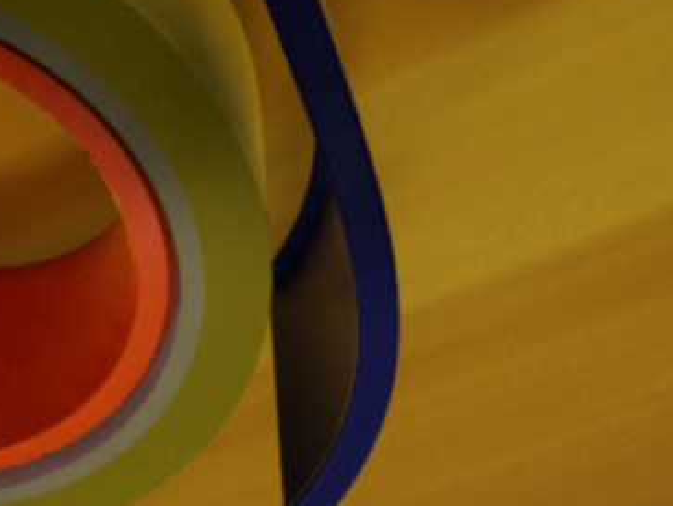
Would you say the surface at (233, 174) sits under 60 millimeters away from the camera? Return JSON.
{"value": false}
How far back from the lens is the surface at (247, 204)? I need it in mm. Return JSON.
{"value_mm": 109}
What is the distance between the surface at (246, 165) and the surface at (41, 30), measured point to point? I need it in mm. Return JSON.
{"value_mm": 28}
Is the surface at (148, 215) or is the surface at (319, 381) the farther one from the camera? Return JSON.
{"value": "surface at (319, 381)"}
